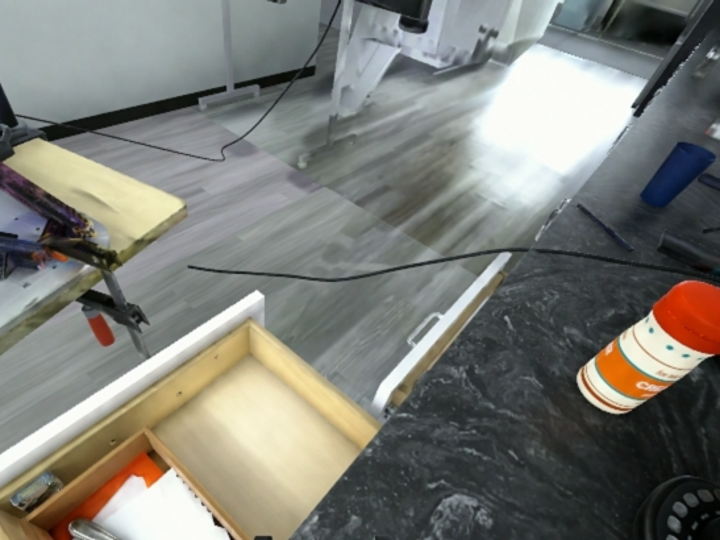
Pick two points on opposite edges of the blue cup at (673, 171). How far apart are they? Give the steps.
Physical span ≈ 7.0 cm
Opposite edges: (663, 162), (687, 185)
Apparent span = √((687 - 663)² + (185 - 162)²) = 33 px
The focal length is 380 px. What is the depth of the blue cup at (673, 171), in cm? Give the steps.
Depth = focal length × physical span / apparent span = 380 × 7.0 / 33 = 80.6 cm
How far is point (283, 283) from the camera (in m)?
1.767
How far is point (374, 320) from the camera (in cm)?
169.2
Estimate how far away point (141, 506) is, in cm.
47.0
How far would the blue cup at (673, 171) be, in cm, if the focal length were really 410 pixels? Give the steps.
Depth = focal length × physical span / apparent span = 410 × 7.0 / 33 = 87.0 cm
